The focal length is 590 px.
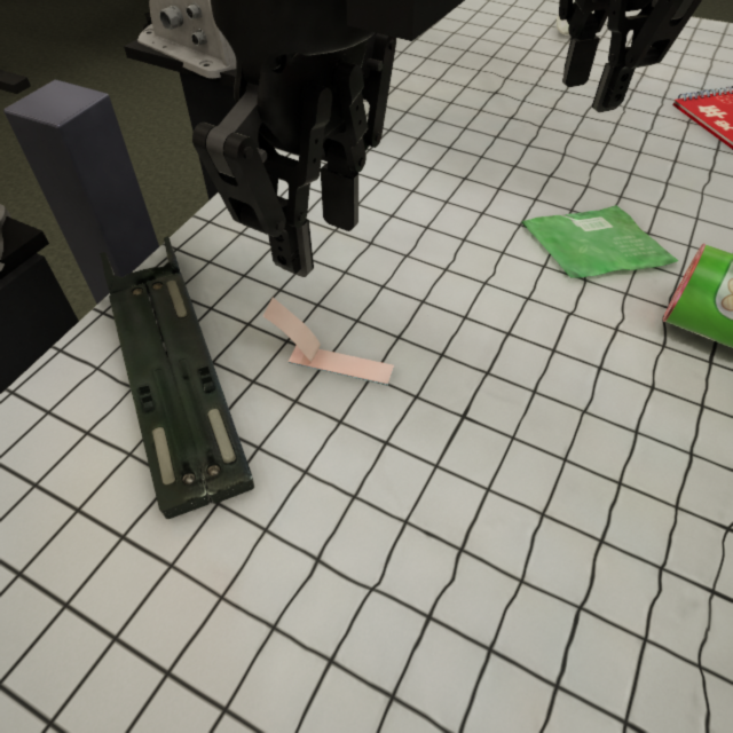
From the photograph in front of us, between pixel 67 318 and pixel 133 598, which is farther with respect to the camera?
pixel 67 318

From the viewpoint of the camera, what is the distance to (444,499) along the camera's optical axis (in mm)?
384

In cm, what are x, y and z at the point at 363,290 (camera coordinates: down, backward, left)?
(-6.5, -50.7, 0.2)

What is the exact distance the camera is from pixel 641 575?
354 millimetres

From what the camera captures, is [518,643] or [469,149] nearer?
[518,643]

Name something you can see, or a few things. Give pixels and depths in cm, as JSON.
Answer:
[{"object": "green flat packet", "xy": [566, 234], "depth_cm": 54.8}, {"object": "spiral-bound calendar", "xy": [710, 117], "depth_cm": 68.3}, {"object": "dark stand", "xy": [178, 384], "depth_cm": 42.3}, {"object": "pink strip", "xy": [275, 316], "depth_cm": 42.8}]

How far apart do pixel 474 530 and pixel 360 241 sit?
0.959ft

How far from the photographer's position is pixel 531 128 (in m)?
0.678

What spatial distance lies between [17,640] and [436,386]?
30.4cm

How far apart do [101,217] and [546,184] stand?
0.517 m

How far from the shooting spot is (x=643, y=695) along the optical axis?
31.3 cm

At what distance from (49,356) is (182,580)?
22.0 cm

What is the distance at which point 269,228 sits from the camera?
28.2 cm

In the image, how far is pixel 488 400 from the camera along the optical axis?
17.11 inches

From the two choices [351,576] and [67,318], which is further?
[67,318]

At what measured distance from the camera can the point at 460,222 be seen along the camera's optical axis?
1.862 feet

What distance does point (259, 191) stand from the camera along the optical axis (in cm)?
26.3

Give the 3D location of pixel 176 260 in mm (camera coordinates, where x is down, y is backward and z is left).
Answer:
(-91, -509, 163)
